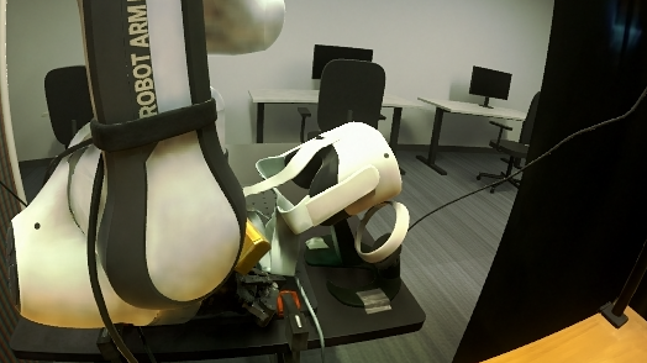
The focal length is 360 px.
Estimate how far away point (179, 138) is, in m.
0.16
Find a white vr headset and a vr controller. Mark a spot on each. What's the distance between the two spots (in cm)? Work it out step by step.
White vr headset: pixel (342, 158), depth: about 44.2 cm
Vr controller: pixel (385, 250), depth: about 46.3 cm
Difference in the image plane: about 12.7 cm
Depth difference = 46.3 - 44.2 = 2.1 cm
Total distance = sqrt(difference in the image plane^2 + depth difference^2) = sqrt(12.7^2 + 2.1^2) = 12.9 cm
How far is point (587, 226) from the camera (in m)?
0.63
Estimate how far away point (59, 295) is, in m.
0.19
